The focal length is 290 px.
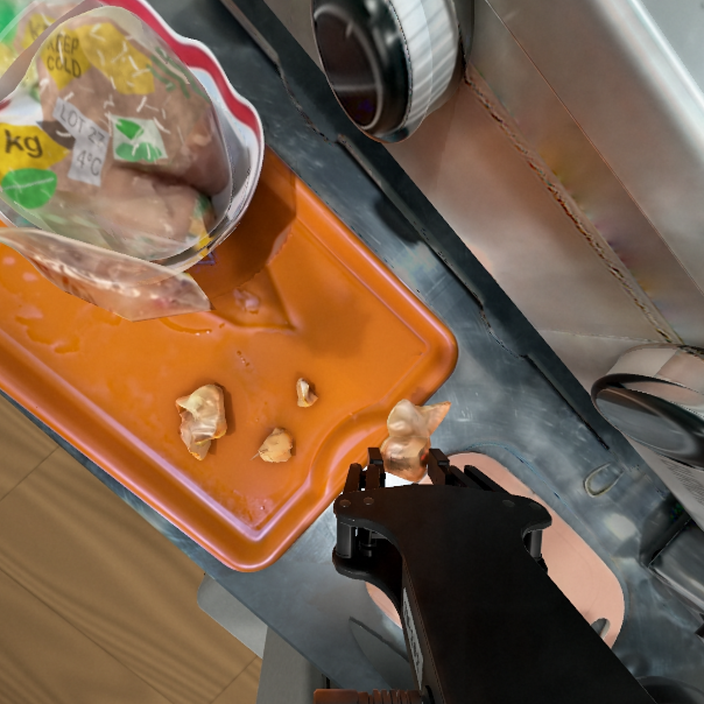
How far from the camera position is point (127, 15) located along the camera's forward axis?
0.584 feet

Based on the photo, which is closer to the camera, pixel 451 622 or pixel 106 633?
pixel 451 622

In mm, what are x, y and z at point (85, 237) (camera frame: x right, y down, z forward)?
(-202, -86, 211)

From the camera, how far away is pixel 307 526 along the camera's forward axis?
0.295 metres

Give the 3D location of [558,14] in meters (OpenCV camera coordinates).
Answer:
(0.063, -0.103, 0.092)

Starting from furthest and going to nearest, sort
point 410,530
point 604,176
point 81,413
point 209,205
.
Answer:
point 81,413, point 209,205, point 604,176, point 410,530

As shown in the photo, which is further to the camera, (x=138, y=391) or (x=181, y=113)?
(x=138, y=391)

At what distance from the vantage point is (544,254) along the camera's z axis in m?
0.178

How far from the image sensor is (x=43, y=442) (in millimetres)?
1016

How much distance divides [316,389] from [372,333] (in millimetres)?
86

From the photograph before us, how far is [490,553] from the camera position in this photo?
0.095 metres

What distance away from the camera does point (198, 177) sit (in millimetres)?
214

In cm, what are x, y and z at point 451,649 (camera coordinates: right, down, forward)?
(2.2, 6.8, 6.5)

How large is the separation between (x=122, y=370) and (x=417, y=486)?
303 millimetres

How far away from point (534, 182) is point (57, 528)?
5.466ft

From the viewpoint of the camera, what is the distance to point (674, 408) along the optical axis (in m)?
0.149

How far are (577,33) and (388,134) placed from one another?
8.5 cm

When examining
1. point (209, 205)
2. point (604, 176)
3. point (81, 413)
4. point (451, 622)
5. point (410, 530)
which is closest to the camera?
point (451, 622)

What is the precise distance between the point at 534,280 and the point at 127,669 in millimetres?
1866

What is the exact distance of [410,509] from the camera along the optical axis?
4.59 inches

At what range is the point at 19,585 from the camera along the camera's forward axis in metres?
1.018

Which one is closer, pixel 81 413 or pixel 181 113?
pixel 181 113

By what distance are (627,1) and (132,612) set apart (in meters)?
1.763
